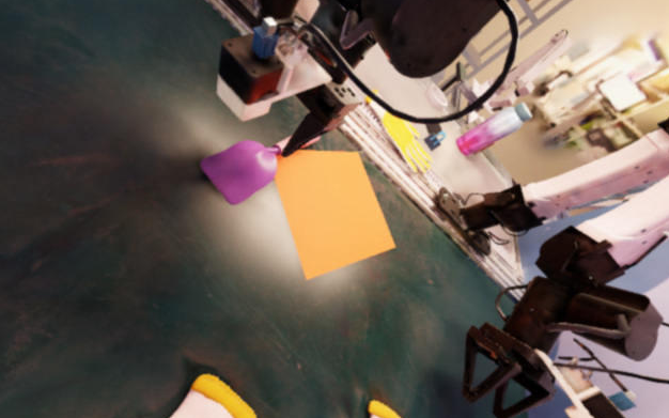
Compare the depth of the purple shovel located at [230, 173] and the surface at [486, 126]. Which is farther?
the surface at [486, 126]
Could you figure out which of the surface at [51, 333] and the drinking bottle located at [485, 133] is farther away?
the drinking bottle located at [485, 133]
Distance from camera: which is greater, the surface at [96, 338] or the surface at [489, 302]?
the surface at [489, 302]
